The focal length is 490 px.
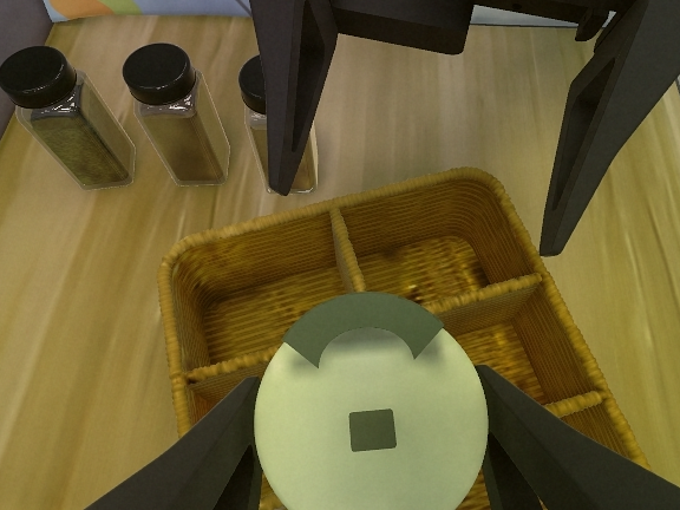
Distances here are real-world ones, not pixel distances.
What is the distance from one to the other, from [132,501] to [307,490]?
0.108ft

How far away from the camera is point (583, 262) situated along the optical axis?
358 millimetres

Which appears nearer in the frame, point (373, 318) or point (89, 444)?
point (373, 318)

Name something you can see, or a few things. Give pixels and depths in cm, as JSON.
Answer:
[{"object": "green herb jar", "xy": [97, 164], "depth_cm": 37.5}]

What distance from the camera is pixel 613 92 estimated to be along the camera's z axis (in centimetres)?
13.1

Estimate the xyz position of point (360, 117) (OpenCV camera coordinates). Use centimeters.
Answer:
(1.9, -12.0, 42.8)

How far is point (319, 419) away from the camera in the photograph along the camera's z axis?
94 millimetres

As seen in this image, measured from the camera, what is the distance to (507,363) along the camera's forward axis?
1.057 ft

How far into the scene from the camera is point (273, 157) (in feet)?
0.521

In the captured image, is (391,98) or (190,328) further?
(391,98)

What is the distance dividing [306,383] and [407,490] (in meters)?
0.027

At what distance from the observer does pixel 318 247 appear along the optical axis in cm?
33.0

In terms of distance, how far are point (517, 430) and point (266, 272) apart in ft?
0.888

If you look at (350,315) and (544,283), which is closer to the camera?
(350,315)

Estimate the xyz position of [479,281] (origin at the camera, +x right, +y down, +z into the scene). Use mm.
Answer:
(102, 19, 350)

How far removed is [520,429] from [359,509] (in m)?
0.032

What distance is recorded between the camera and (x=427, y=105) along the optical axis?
431 millimetres

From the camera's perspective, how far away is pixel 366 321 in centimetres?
10.2
